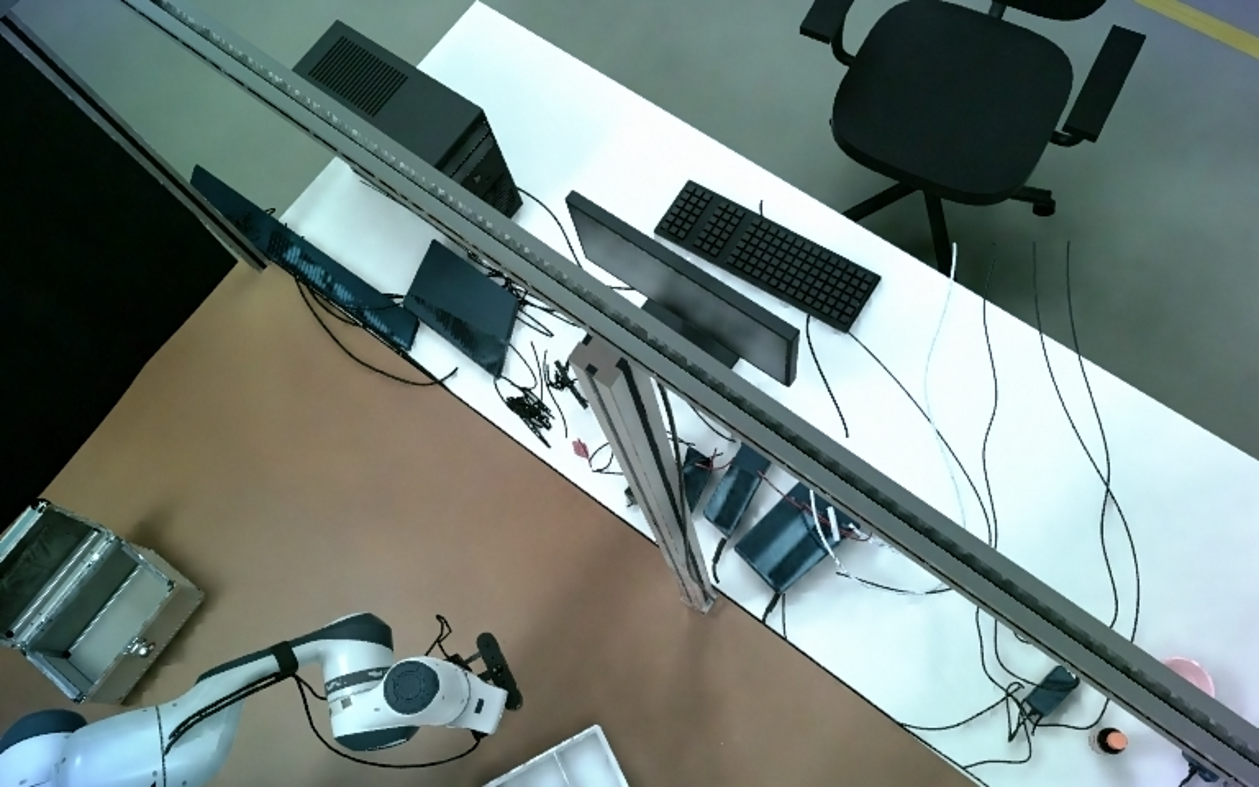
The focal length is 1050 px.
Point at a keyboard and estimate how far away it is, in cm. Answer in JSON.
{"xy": [751, 243], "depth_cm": 205.6}
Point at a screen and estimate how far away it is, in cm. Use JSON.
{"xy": [709, 317], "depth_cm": 183.2}
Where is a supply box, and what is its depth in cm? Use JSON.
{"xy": [786, 551], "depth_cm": 183.1}
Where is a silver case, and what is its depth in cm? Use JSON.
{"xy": [135, 610], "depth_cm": 196.9}
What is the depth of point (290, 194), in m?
3.098
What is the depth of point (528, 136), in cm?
222.0
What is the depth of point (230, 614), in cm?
195.1
